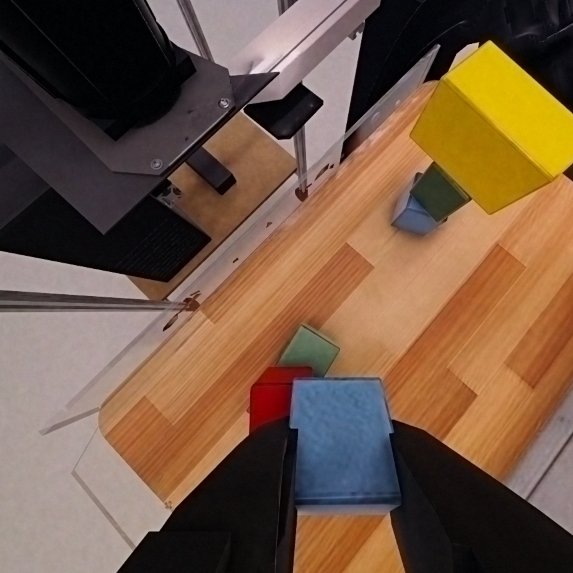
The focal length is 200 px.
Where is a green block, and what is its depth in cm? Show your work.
Pixel: (444, 199)
Edges: (420, 177), (455, 211)
Span in pixels = √((455 - 420)² + (211 - 177)²) = 49 px
True span ≈ 2.8 cm
Depth = focal length · true span / span in pixels = 200 · 2.8 / 49 = 11.4 cm
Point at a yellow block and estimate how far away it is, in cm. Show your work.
Pixel: (480, 106)
Edges: (442, 76), (550, 182)
Span in pixels = √((550 - 442)² + (182 - 76)²) = 151 px
True span ≈ 5.9 cm
Depth = focal length · true span / span in pixels = 200 · 5.9 / 151 = 7.8 cm
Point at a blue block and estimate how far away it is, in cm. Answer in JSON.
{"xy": [328, 451], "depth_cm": 5.2}
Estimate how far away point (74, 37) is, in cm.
11.0
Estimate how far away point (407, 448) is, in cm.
4.8
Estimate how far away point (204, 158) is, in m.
0.530
